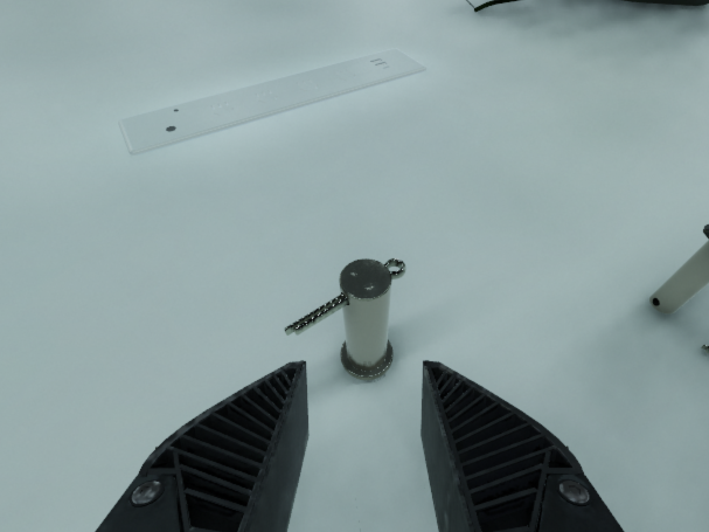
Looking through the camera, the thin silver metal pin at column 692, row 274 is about 17.4 cm away.
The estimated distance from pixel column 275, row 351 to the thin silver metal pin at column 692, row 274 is 21.0 cm.
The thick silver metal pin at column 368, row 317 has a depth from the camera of 14.1 cm.
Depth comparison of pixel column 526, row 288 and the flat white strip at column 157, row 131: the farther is the flat white strip at column 157, row 131.
